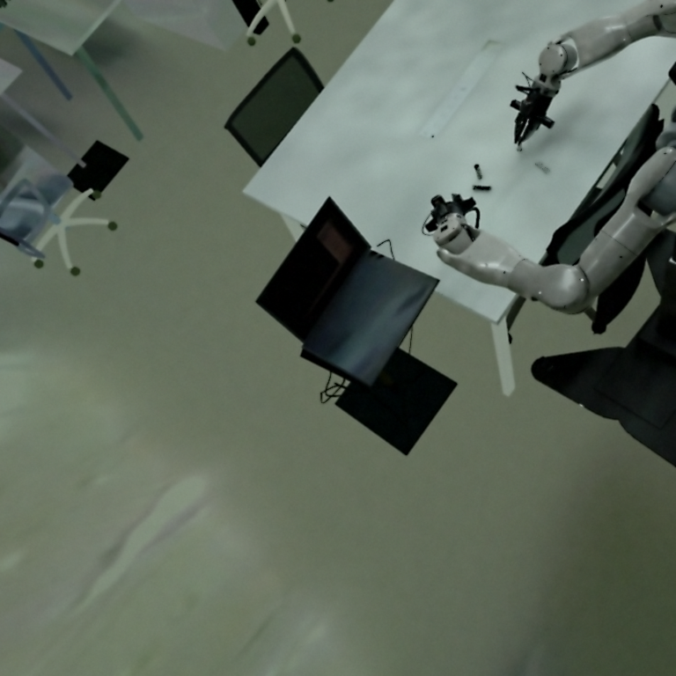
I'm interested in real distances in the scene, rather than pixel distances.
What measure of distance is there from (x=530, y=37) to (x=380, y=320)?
121.6cm

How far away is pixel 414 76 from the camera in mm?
2267

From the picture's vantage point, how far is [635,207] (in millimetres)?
1238

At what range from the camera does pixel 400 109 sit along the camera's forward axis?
2.23m

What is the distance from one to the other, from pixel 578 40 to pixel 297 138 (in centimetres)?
108.6

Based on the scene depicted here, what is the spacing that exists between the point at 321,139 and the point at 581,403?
4.527ft

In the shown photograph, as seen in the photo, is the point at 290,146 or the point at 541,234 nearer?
the point at 541,234

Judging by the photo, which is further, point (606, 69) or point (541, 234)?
point (606, 69)

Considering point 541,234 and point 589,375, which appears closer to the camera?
point 541,234

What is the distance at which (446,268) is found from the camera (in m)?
1.88

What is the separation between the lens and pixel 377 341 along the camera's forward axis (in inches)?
66.79

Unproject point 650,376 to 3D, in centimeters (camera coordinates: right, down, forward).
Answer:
(111.5, 13.7, 217.8)

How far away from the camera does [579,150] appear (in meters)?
1.87

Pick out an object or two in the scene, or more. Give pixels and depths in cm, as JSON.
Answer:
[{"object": "laptop", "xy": [311, 289], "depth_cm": 170.6}]

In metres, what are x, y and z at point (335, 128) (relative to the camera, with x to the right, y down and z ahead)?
(-0.008, -0.796, 2.311)

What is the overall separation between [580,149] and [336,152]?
850 mm

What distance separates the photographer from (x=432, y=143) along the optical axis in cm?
210.1

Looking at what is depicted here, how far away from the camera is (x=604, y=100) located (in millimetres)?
1909
